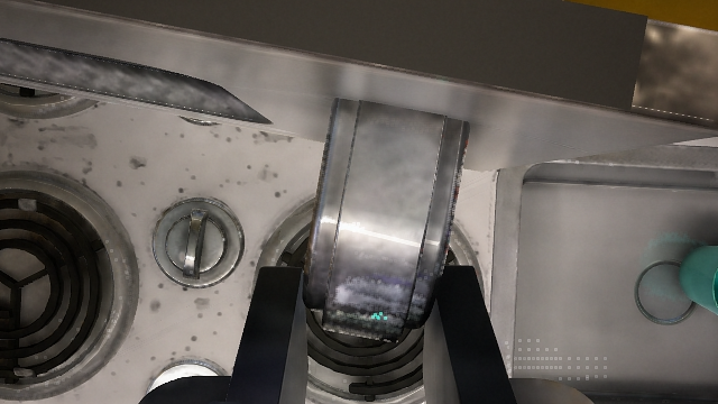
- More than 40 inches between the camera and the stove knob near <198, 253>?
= Nope
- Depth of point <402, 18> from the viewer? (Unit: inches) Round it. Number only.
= 3
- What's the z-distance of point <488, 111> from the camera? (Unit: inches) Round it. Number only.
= 4
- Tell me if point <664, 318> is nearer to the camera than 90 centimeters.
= Yep
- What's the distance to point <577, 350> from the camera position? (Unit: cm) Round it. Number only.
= 55
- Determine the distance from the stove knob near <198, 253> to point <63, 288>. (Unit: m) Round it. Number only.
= 0.08
